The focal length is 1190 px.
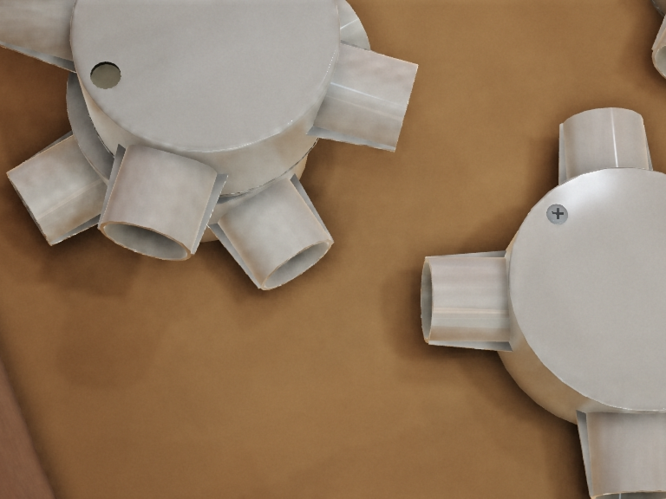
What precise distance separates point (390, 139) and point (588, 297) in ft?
0.204

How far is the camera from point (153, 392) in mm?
303

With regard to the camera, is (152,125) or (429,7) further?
(429,7)

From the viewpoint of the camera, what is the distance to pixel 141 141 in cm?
26.5

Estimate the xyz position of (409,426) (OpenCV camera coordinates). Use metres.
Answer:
(0.020, 0.046, 0.305)

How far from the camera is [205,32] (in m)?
0.273

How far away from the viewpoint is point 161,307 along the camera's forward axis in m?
0.311

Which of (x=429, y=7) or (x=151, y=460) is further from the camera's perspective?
(x=429, y=7)

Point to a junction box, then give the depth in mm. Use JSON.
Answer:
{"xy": [582, 338], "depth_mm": 285}

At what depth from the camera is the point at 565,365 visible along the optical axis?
283 millimetres

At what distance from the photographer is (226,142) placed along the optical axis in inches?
10.40

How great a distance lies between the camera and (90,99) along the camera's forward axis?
0.268 metres

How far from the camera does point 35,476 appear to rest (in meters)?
0.280

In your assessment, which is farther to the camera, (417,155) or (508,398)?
(417,155)

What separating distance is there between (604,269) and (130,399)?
4.86 inches

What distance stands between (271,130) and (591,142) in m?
0.091

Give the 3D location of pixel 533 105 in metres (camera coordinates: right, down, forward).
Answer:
(0.057, -0.041, 0.336)

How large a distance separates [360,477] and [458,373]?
0.123ft
